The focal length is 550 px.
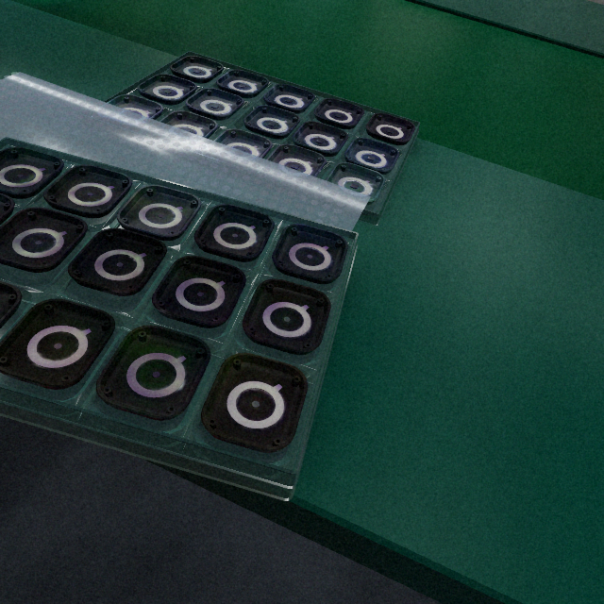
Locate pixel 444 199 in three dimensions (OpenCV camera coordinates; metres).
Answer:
(0.104, -0.074, 0.398)

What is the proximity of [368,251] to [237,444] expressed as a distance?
16.8cm

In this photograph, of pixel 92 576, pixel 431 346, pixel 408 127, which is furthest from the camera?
pixel 92 576

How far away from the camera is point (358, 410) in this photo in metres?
0.248

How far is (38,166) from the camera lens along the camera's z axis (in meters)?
0.318

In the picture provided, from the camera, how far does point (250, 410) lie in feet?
0.726

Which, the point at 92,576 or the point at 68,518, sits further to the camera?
the point at 68,518

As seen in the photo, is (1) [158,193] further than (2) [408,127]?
No

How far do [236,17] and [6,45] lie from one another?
0.267 m

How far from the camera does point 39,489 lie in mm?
922

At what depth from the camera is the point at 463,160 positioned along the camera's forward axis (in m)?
0.448

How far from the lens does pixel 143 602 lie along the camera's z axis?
2.711 ft

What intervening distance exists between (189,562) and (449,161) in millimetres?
749

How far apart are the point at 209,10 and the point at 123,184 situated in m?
0.415

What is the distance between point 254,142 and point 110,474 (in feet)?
2.500

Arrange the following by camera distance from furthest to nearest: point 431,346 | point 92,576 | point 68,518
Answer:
1. point 68,518
2. point 92,576
3. point 431,346

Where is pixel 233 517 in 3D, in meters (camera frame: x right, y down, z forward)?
(-0.118, 0.371, 0.943)

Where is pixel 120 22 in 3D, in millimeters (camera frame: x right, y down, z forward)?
(-186, -286, 560)

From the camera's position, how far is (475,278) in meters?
0.335

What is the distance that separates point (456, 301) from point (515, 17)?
2.318 ft

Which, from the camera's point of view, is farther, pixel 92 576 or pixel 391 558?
pixel 92 576

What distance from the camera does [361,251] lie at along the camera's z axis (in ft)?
1.101

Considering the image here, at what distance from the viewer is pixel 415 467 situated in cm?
23.2
